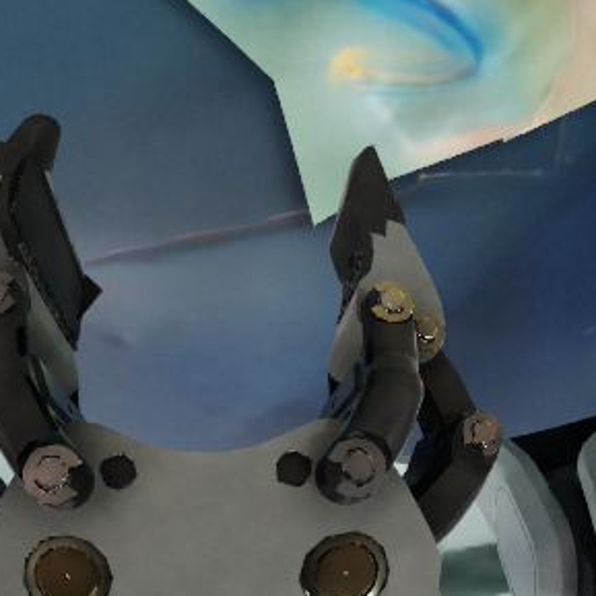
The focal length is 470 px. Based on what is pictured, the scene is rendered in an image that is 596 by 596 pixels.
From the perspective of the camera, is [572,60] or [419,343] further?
[572,60]

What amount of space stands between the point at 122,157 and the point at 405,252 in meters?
0.13

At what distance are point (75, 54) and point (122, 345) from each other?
152mm

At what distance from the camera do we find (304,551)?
6.3 centimetres

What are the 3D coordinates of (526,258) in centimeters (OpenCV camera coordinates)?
(11.1, -1.3, 21.0)

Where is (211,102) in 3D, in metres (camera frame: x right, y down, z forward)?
(-0.032, -0.075, 0.166)

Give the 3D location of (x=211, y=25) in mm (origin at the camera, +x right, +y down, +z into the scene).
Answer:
(-29, -98, 149)

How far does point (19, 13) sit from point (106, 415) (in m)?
0.24

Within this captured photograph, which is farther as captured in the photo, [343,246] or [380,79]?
[380,79]

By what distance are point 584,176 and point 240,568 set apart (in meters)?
0.21

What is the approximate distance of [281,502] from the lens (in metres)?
0.07

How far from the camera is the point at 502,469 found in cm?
47.6

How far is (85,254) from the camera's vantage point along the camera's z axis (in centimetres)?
20.8

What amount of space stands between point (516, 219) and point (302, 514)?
176 millimetres

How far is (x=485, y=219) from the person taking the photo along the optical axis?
19.8 cm

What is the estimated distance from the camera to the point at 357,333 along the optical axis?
93 millimetres

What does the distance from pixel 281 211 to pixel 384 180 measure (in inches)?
3.35

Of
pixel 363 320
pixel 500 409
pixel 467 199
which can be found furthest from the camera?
pixel 500 409

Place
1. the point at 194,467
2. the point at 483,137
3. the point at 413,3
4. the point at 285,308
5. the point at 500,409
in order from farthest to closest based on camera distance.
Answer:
the point at 500,409, the point at 285,308, the point at 483,137, the point at 413,3, the point at 194,467

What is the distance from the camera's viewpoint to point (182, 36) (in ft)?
0.49

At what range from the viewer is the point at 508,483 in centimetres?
44.0

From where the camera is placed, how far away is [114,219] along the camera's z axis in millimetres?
196

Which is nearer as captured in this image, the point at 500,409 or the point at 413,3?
the point at 413,3
